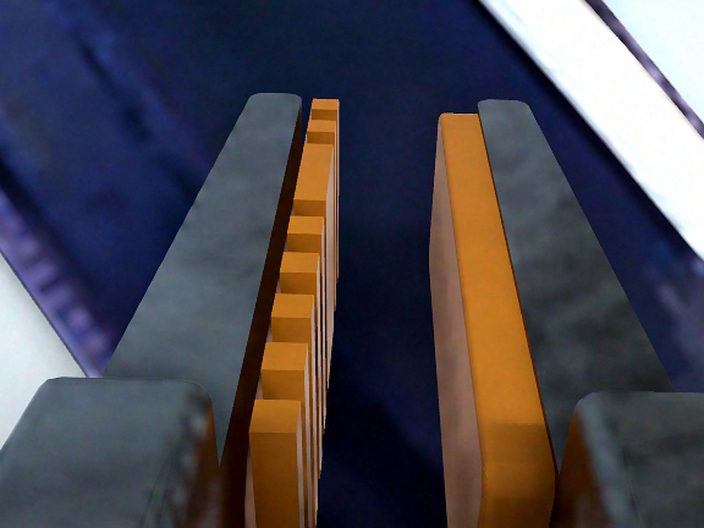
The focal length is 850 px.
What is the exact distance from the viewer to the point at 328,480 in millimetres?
85

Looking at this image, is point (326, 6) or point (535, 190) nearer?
point (535, 190)

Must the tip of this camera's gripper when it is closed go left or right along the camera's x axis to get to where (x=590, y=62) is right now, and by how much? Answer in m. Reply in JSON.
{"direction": "right", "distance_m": 0.025}

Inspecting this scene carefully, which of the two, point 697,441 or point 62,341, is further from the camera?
point 62,341

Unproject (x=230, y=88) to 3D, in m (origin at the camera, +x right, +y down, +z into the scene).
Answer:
(-0.013, -0.019, 0.091)

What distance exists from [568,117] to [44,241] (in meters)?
0.059

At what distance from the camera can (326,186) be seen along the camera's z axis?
5.4cm

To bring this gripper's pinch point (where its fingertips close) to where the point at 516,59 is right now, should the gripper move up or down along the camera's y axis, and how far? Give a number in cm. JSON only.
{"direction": "up", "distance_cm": 1.7}

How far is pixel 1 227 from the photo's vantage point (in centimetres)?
8.5

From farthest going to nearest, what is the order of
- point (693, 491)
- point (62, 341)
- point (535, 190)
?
point (62, 341), point (535, 190), point (693, 491)

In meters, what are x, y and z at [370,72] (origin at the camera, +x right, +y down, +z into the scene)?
(0.002, -0.021, 0.094)

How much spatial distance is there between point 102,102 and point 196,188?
1.3 centimetres

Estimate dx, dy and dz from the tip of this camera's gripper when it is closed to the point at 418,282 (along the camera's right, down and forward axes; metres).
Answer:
(0.004, 0.008, 0.020)

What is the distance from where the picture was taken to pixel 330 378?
0.087 meters

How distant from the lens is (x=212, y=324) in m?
0.043

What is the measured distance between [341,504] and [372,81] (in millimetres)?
45

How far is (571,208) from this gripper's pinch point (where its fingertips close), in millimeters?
21

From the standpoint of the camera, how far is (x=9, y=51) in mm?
89

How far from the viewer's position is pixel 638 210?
0.315 feet

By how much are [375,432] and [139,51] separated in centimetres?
4.7

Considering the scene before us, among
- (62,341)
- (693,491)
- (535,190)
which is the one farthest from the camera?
(62,341)

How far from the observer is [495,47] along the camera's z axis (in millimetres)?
97

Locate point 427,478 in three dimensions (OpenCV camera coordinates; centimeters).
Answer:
(0.8, 2.2, 8.6)

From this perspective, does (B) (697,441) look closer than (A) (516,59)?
Yes

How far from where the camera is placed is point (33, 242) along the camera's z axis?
0.278ft
